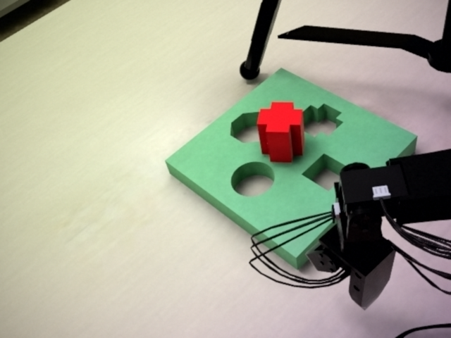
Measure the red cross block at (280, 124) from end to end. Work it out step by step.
Actual span ≈ 5.6 cm
Opposite edges: (280, 102), (280, 162)
Span in the image = 162 - 102 = 60 px
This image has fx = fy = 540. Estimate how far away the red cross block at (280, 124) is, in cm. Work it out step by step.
Depth = focal length · actual span / span in the image = 540 · 5.6 / 60 = 50.4 cm
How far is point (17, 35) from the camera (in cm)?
77.3
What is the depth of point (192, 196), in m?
0.532
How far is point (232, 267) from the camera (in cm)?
47.3
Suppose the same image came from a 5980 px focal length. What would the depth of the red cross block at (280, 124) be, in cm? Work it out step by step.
Depth = focal length · actual span / span in the image = 5980 · 5.6 / 60 = 558.1 cm
